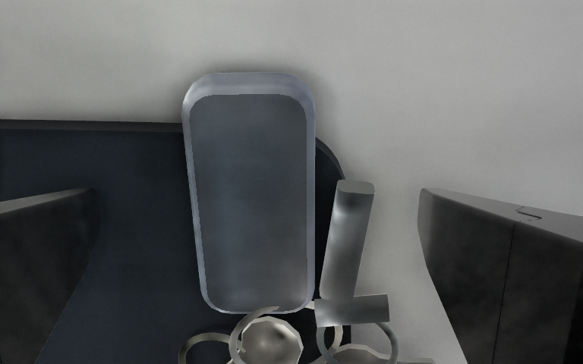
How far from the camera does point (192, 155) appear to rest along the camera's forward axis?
15.6 centimetres

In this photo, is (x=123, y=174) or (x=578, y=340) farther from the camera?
(x=123, y=174)

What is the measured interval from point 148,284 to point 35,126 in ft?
0.177

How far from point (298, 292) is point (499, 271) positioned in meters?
0.073

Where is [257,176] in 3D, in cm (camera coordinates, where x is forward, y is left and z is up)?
(15.9, 0.8, 0.1)

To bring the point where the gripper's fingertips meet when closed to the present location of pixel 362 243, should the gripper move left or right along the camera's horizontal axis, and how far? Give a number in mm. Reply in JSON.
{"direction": "right", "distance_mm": 25}

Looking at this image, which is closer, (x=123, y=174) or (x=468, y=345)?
(x=468, y=345)

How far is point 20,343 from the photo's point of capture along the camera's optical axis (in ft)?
0.408

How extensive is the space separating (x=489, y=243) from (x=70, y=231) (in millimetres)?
84

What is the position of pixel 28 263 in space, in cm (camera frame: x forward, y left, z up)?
(12.5, 4.8, -1.5)

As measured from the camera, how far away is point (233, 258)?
172mm

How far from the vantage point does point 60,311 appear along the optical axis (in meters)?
0.140

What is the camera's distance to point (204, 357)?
0.675 ft

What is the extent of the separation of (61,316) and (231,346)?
51mm

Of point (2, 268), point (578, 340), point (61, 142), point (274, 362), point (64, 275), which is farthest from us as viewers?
point (274, 362)

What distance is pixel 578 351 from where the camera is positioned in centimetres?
9.3

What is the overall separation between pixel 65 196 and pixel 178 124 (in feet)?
0.118

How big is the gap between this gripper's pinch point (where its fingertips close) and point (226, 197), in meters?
0.008

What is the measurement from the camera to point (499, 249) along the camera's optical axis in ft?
0.370

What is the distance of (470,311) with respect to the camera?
127 millimetres

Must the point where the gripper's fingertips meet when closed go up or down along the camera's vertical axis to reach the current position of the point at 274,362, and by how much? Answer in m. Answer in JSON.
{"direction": "down", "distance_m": 0.046}

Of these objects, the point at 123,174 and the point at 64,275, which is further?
the point at 123,174

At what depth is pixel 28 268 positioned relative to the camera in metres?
0.126

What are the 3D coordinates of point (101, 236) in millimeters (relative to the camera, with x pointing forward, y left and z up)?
(181, 50, -15)

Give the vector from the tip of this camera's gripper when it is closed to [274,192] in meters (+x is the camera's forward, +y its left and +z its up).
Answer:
(0.000, -0.004, 0.003)

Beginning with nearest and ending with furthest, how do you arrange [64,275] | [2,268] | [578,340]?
1. [578,340]
2. [2,268]
3. [64,275]
